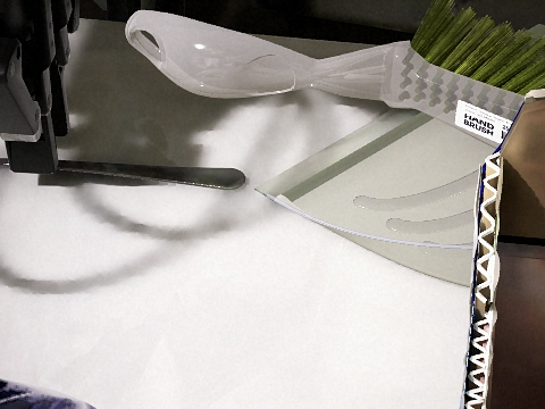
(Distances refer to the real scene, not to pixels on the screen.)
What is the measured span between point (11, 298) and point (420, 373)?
7.12 inches

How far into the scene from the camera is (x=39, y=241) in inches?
25.08

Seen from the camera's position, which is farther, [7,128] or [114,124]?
[114,124]

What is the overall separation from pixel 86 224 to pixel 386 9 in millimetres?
1507

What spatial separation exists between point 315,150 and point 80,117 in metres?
0.122

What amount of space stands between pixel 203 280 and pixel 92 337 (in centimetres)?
5.8

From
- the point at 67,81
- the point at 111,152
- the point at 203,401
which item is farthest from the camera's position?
the point at 67,81

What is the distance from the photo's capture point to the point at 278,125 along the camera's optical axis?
0.702 meters

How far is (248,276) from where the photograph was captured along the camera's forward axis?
61.9cm

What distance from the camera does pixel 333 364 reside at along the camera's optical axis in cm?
57.9

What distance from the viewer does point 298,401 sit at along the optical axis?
564 millimetres

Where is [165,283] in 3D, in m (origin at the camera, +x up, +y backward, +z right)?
(-0.035, -0.616, -0.048)

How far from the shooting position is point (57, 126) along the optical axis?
0.666 m

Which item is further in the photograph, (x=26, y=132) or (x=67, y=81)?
(x=67, y=81)

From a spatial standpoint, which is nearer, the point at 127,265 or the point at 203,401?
the point at 203,401

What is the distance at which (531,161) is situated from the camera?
0.268 metres

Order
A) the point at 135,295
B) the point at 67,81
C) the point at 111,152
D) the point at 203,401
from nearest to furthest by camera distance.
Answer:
the point at 203,401
the point at 135,295
the point at 111,152
the point at 67,81

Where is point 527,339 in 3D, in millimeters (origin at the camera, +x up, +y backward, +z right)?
(-28, -293, 54)

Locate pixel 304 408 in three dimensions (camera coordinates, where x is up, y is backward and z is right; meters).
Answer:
(-0.082, -0.561, 0.013)

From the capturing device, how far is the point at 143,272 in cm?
62.1

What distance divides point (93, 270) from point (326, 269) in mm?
104

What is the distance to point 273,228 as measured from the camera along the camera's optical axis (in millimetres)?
643

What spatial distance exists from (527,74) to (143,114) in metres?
0.193
